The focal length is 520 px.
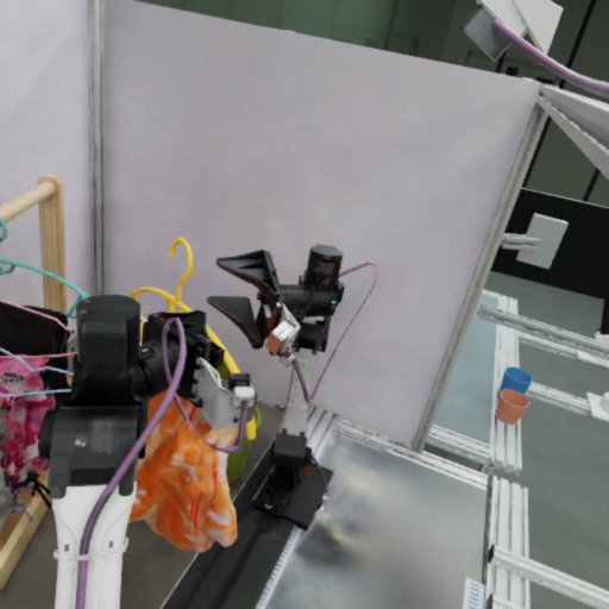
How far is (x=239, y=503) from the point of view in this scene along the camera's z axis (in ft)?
3.842

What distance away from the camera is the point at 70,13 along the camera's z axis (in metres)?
1.210

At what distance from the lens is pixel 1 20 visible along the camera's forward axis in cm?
105.8

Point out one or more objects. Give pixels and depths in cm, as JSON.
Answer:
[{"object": "wooden clothes rack", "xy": [55, 250], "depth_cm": 114.9}, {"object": "yellow hanger", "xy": [186, 308], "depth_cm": 69.3}, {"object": "teal hanger", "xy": [70, 314], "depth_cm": 94.8}]

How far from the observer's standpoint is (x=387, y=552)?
111.6 cm

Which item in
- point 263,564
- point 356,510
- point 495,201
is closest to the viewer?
point 263,564

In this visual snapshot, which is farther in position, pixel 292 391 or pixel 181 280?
pixel 292 391

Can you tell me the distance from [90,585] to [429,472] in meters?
1.085

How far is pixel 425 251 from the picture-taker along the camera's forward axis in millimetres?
1218

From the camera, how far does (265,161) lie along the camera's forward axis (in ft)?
4.170

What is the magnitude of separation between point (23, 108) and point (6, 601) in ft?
3.269

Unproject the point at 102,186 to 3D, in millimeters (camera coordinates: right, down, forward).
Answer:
(-565, -332, 1458)

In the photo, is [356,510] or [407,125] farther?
[356,510]

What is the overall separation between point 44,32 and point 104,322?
102.2 centimetres

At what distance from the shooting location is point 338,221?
4.151ft

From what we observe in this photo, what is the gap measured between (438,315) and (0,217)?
0.945 meters

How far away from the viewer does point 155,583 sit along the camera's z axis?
38.00 inches

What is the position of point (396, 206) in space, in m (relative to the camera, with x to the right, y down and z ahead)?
(0.213, -0.226, 1.201)
